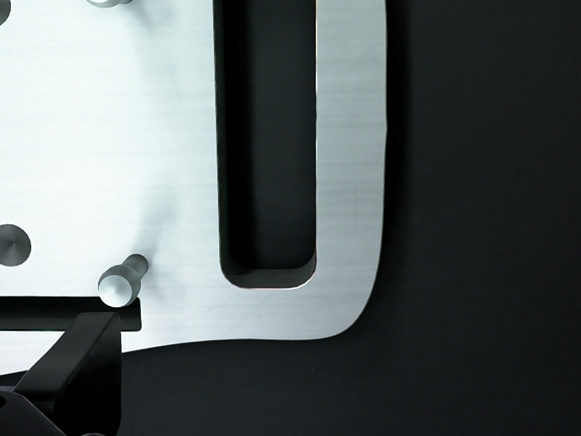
depth at the spot at (28, 84):
22.6cm
camera-nearest of the spot at (246, 356) and the spot at (107, 300):
the spot at (107, 300)
the spot at (374, 17) distance to camera:
21.9cm
true distance the spot at (436, 27) to the spot at (163, 429):
16.0cm
estimated 3D distance, the spot at (65, 260) to the spot at (374, 17):
11.5cm
